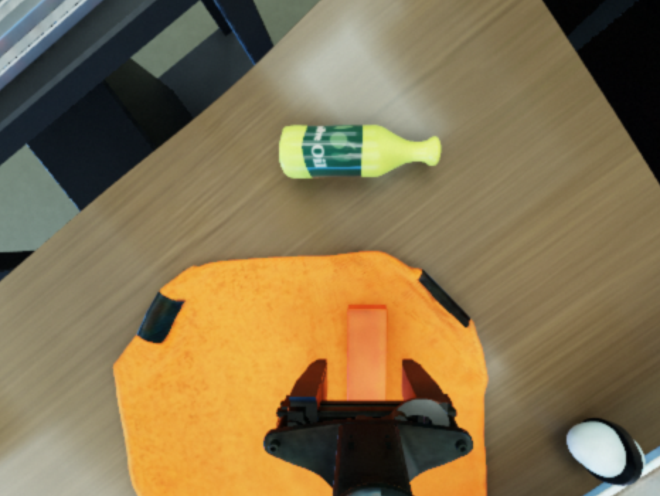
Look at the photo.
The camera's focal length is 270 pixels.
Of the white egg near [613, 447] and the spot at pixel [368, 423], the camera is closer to the spot at pixel [368, 423].
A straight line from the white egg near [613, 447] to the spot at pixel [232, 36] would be 104.0 cm long.
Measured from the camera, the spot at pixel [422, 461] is 12.4 cm away.
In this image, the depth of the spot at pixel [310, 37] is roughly 20.3 cm.
